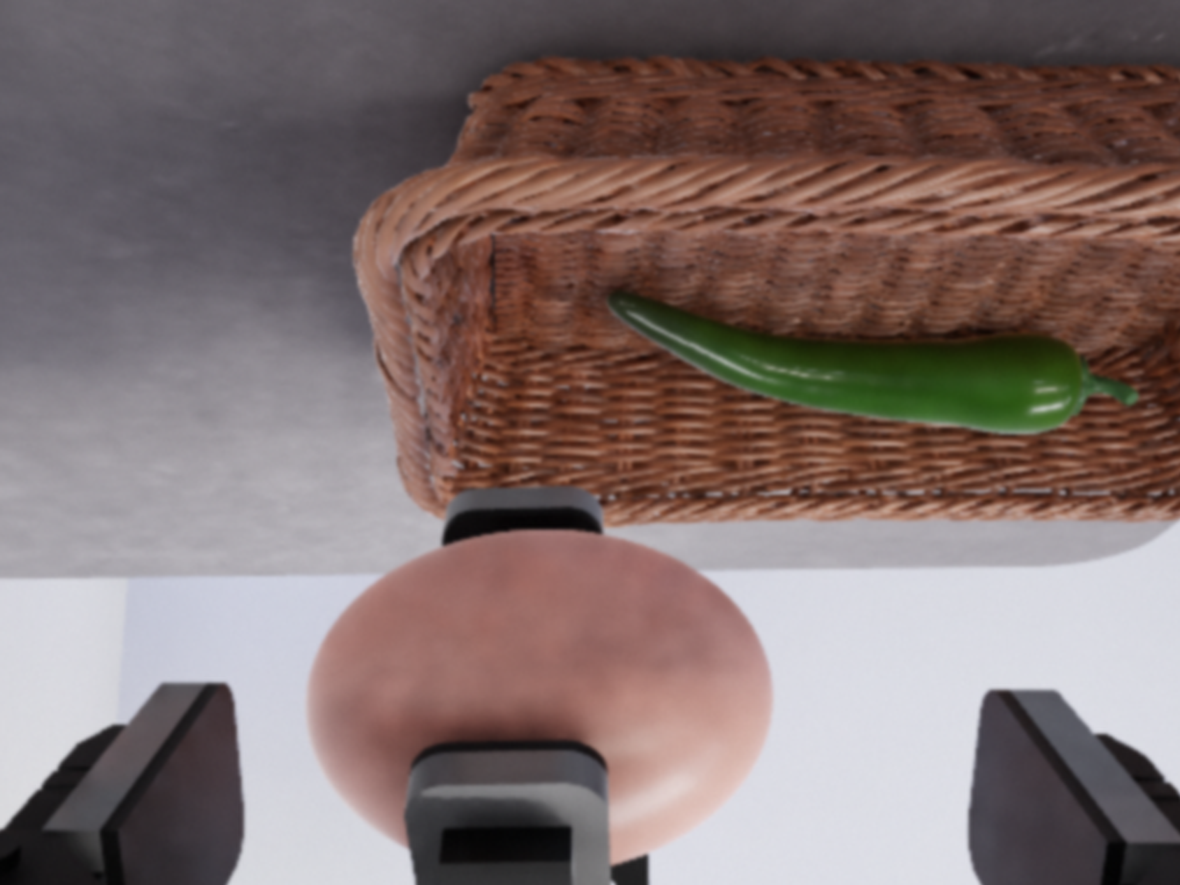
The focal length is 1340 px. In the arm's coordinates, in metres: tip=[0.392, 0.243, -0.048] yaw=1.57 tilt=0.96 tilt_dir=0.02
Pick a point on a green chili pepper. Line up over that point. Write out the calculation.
Green chili pepper: at (1009, 393)
Where the gripper would land: (599, 540)
Offset right in the picture ≈ 0.134 m
Offset up in the picture ≈ -0.238 m (measured parallel to the ground, though from here the point appears above the landing spot)
Picture right, in the arm's axes = (cos(yaw), sin(yaw)) = (cos(1.57), sin(1.57)) = (0.001, 1.000)
Picture up, in the arm's axes = (-sin(yaw), cos(yaw)) = (-1.000, 0.001)
Move = offset right × picture right + offset up × picture up = 0.134 × (0.001, 1.000) + (-0.238) × (-1.000, 0.001) = (0.238, 0.134) m
Goal = tip + move = (0.392, 0.243) + (0.238, 0.134) = (0.630, 0.377) m
Length of the move = √(0.238² + 0.134²) = 0.273 m
Already lined up (within 0.02 m)? 0.273 ≥ 0.02, so no
